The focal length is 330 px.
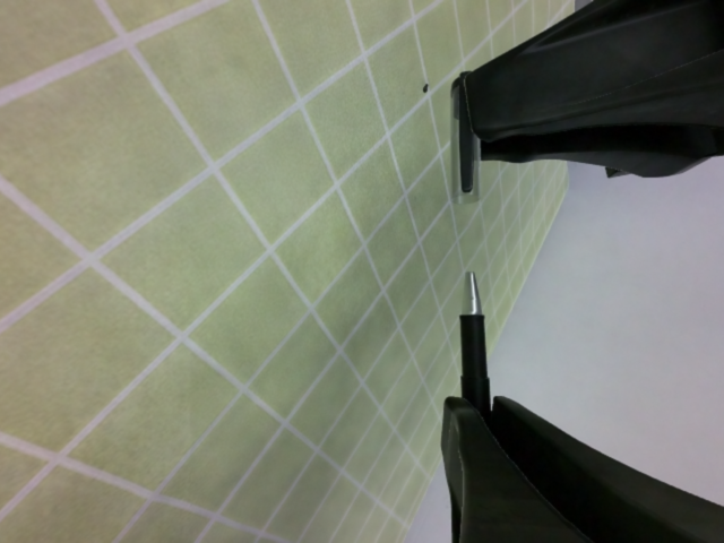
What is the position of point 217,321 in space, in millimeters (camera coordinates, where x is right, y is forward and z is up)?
(-57, 124, -20)

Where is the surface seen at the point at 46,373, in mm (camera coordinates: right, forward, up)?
(-89, 87, -29)

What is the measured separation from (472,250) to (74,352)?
286mm

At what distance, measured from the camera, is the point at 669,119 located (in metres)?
0.097

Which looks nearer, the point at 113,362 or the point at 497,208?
the point at 113,362

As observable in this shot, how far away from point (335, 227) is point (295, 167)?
0.037 m

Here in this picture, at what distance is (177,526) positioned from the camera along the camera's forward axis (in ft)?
0.424

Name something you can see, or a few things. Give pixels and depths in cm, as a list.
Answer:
- black pen (474, 385): 11.2 cm
- clear pen cap (471, 192): 11.0 cm

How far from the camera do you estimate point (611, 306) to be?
420 millimetres

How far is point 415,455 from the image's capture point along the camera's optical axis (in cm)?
30.7

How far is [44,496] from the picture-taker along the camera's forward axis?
9.2 cm

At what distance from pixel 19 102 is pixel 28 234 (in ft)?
0.104

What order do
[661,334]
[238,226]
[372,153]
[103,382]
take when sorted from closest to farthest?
[103,382] → [238,226] → [372,153] → [661,334]

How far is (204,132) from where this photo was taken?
0.348 ft

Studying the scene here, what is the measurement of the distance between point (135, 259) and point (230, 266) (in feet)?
0.106

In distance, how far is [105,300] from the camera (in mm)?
94

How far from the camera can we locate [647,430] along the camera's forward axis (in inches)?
12.86

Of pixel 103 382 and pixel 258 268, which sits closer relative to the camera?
pixel 103 382
